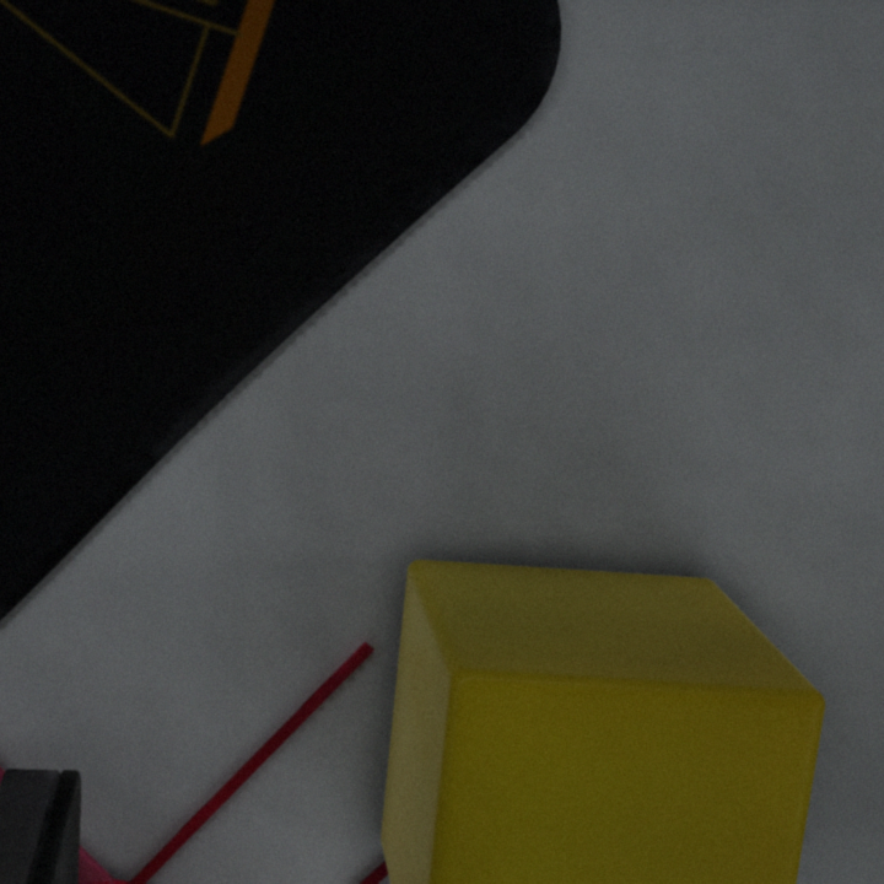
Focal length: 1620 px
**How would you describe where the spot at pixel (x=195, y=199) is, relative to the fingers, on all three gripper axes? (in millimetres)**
36mm left, 56mm up, 91mm forward

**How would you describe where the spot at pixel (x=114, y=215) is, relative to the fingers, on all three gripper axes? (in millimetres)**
48mm left, 54mm up, 91mm forward

